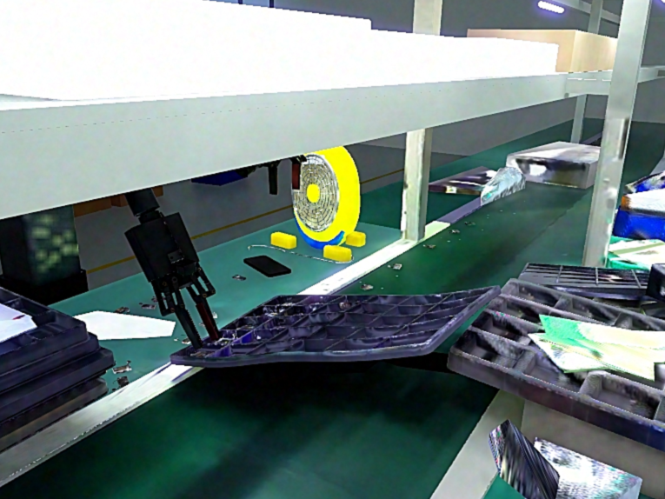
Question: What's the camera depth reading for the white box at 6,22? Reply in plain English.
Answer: That's 453 mm.

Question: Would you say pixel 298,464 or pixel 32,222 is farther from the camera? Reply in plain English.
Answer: Pixel 32,222 is further away.

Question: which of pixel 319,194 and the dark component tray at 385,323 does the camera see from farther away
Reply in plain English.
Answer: Pixel 319,194, it's more distant.

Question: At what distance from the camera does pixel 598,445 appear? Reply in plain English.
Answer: That's 870 mm.

